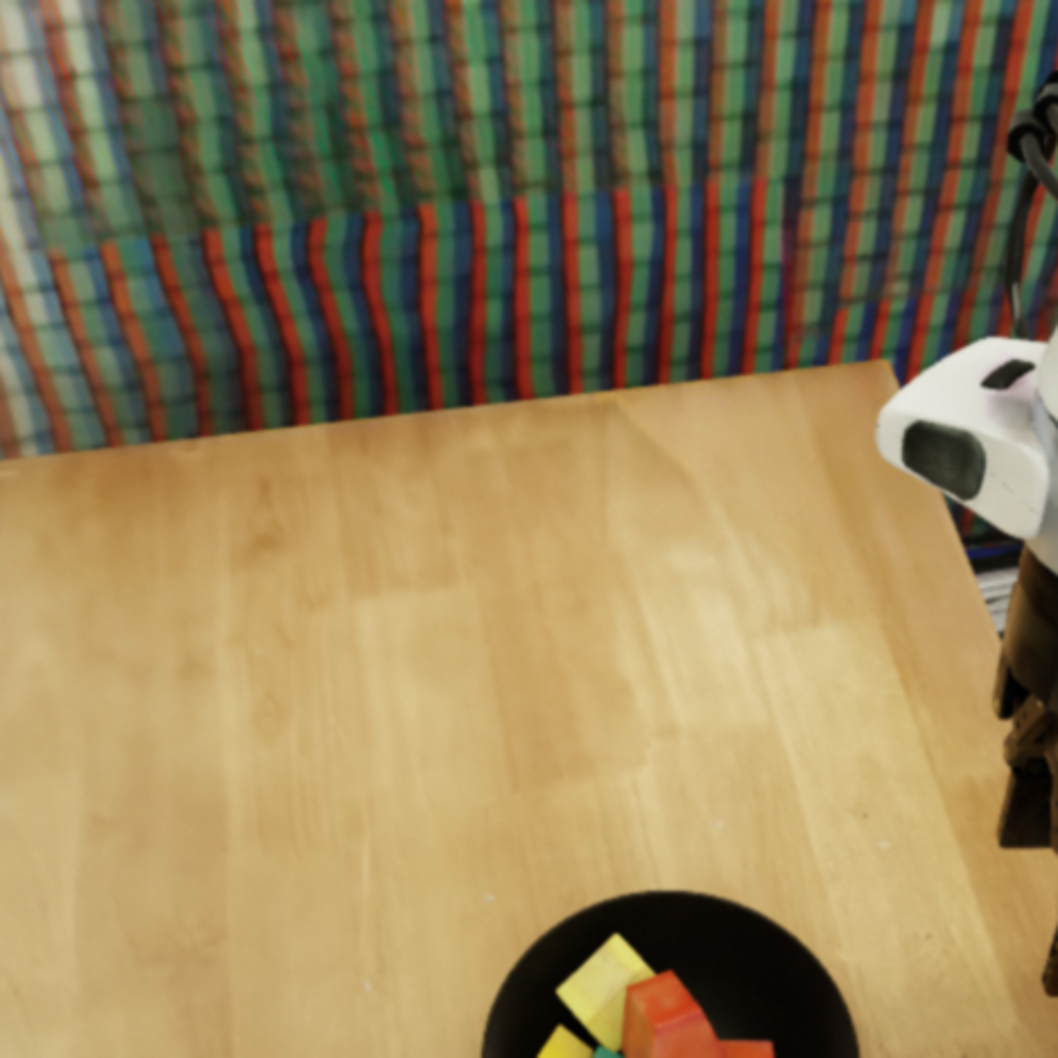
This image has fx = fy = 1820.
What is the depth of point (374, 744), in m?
1.018
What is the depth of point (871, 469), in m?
1.167
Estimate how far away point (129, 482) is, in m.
1.146
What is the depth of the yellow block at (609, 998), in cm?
82.7
